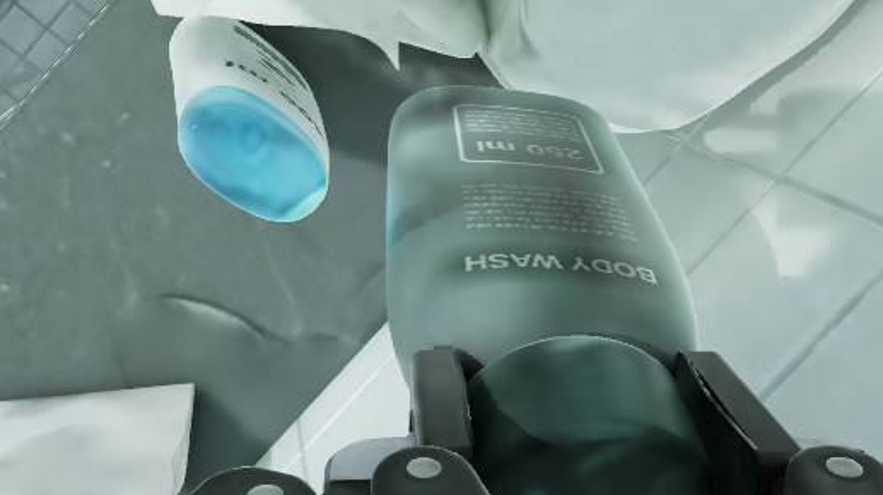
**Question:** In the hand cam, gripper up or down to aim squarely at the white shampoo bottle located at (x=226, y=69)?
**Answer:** Up.

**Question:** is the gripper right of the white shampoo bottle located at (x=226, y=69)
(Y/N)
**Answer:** Y.

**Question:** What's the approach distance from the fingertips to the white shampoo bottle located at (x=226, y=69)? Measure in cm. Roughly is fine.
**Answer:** Roughly 17cm.

